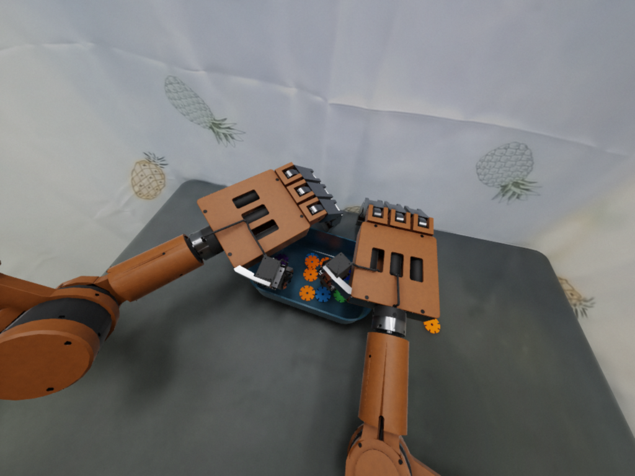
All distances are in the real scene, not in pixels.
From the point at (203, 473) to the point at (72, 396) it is 23.4 cm.
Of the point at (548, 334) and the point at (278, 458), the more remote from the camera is the point at (548, 334).
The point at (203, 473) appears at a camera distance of 27.8 cm.
